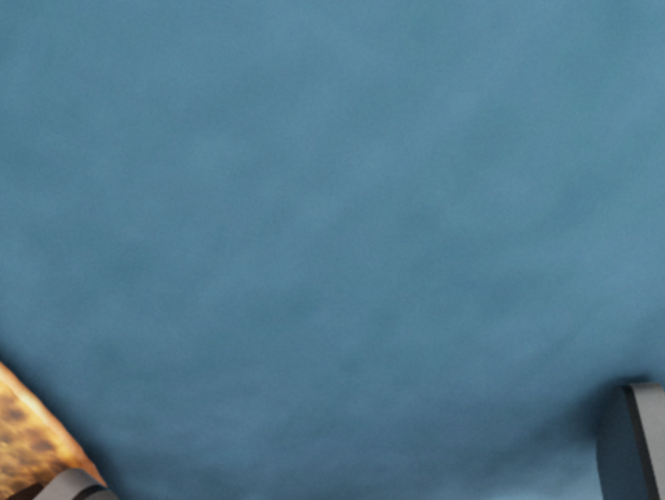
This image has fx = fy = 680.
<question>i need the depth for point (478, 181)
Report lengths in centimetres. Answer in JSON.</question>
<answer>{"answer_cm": 7.3}</answer>
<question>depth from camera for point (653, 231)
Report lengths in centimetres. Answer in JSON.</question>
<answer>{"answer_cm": 8.0}</answer>
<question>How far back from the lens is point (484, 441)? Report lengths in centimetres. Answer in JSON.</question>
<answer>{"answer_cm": 10.8}</answer>
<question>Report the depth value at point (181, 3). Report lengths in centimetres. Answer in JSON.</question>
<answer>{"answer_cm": 5.8}</answer>
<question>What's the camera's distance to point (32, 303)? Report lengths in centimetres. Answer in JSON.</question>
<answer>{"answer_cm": 8.2}</answer>
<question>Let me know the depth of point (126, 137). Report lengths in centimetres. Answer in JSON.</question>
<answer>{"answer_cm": 6.7}</answer>
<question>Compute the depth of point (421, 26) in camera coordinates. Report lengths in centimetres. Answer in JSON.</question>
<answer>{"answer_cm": 6.1}</answer>
